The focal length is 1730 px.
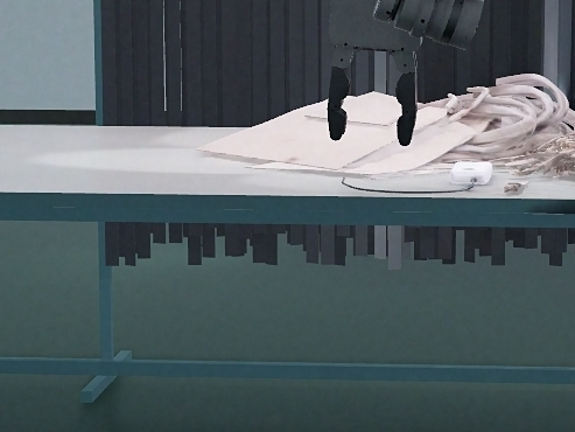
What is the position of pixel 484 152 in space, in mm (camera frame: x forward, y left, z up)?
(3409, -390, 126)

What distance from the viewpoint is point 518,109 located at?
3.649 meters

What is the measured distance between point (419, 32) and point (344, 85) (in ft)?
1.217

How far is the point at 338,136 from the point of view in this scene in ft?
9.693

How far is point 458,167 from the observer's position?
10.383ft

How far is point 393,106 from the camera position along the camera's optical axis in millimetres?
3585

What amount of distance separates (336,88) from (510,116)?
69.1 centimetres

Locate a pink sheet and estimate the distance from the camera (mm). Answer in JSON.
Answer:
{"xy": [314, 145], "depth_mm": 3463}

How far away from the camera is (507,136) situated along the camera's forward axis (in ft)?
11.236

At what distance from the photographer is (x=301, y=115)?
3.699 metres

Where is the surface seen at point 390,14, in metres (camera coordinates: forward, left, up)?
(2.568, -0.153, 0.300)

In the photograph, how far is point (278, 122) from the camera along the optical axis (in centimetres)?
370.2

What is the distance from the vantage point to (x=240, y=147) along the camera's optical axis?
3.557 m
